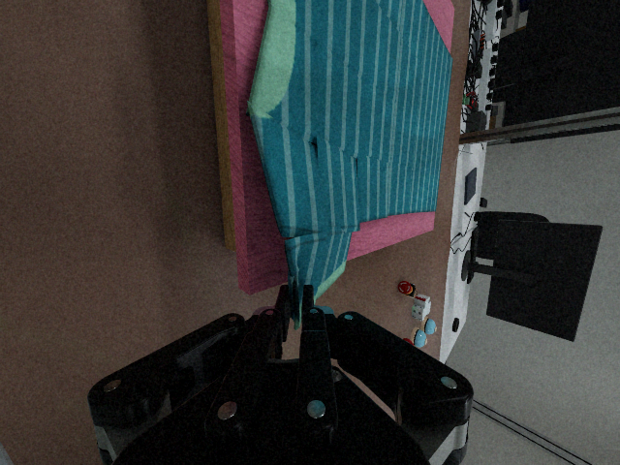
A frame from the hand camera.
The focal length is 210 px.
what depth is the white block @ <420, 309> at Maybe 71.7 centimeters.
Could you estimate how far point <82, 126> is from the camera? I'd say 16.5 centimeters.
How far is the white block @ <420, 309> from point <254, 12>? 81.3 centimeters or so.
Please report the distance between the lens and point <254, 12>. About 15.1 centimeters.
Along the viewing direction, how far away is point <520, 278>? It's about 116.2 centimeters away.
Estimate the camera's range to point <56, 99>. Its depth is about 15.5 centimeters.
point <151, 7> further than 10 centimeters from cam Yes.
